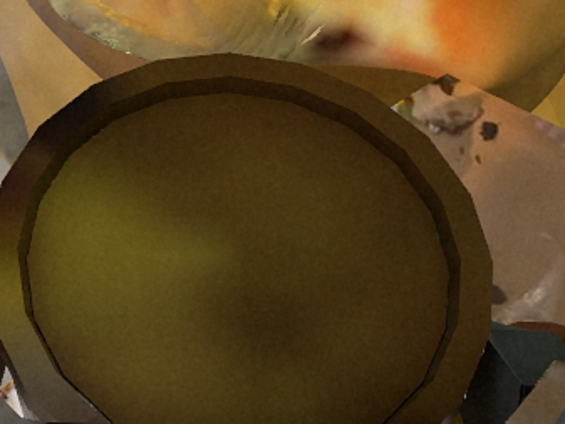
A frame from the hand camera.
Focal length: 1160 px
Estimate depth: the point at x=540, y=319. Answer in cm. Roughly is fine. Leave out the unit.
48
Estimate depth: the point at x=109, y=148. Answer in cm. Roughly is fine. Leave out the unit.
20
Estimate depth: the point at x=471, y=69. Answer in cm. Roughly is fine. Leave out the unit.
55
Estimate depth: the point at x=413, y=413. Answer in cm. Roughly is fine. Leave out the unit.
18
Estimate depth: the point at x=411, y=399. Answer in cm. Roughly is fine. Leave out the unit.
19
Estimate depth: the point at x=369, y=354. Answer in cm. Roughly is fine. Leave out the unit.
19
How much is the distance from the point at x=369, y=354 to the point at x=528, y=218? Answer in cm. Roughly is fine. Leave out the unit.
33
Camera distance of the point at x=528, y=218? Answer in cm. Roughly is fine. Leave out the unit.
50
